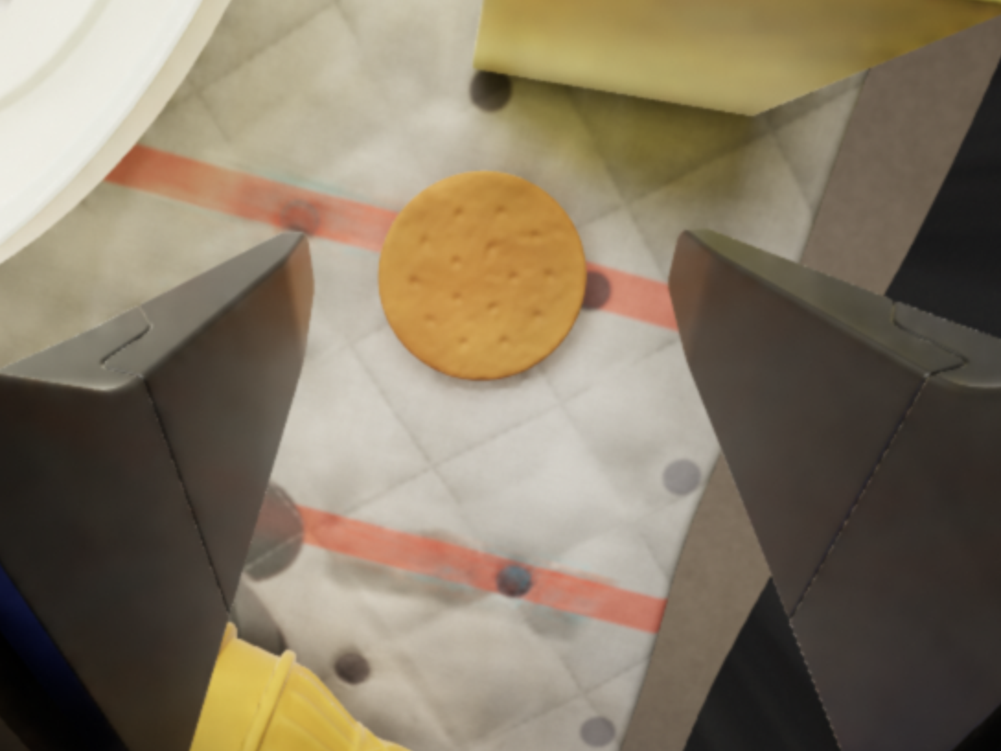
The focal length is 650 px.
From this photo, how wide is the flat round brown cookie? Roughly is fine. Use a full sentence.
The width across the flat round brown cookie works out to 4 cm.
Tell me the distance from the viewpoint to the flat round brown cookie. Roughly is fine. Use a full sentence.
The flat round brown cookie is at a depth of 13 cm.
